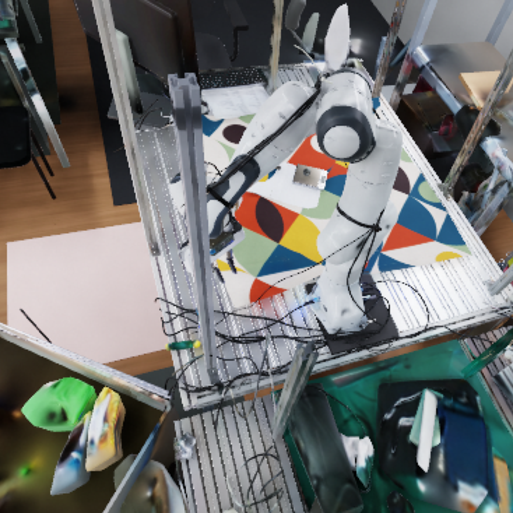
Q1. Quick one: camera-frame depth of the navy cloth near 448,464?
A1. 1.20 meters

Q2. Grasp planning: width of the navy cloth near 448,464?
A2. 0.34 meters

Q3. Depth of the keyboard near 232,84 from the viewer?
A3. 1.86 meters

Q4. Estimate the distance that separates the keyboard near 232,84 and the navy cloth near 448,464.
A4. 1.73 meters

